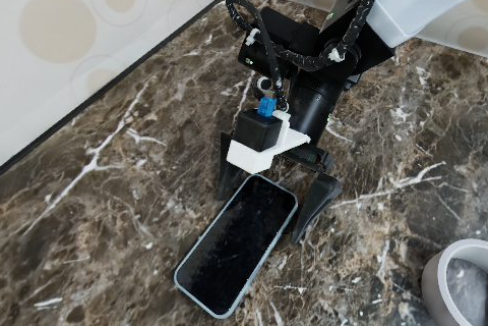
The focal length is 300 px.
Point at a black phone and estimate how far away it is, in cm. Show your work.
Pixel: (242, 253)
Edges: (212, 225), (261, 259)
Apparent size = sqrt((261 - 212)**2 + (259 - 225)**2) = 60 px
Actual size ~ 6.9 cm
Distance = focal length * actual size / apparent size = 300 * 6.9 / 60 = 34.5 cm
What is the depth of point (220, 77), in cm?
51.2
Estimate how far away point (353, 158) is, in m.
0.412
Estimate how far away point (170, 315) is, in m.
0.299
